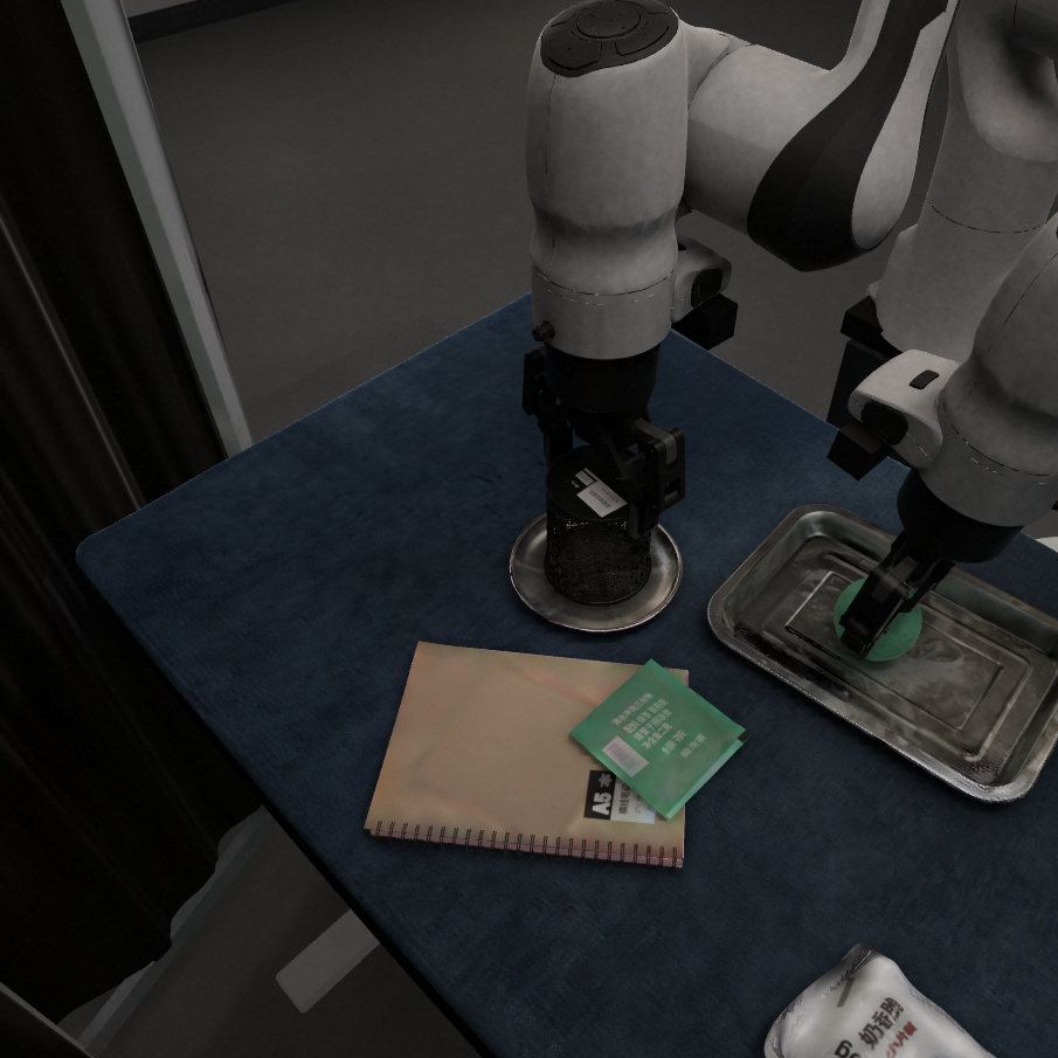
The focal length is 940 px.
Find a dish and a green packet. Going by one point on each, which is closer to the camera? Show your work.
Dish: at (663, 579), depth ≈ 75.6 cm
Green packet: at (642, 749), depth ≈ 63.1 cm
Comparison: 63.1 < 75.6
Closer to the camera: green packet
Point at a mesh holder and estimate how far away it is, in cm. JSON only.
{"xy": [587, 479], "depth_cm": 70.0}
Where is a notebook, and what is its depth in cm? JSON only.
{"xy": [502, 785], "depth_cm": 62.0}
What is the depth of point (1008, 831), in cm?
61.8
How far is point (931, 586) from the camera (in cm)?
60.9
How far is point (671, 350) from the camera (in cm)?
97.7
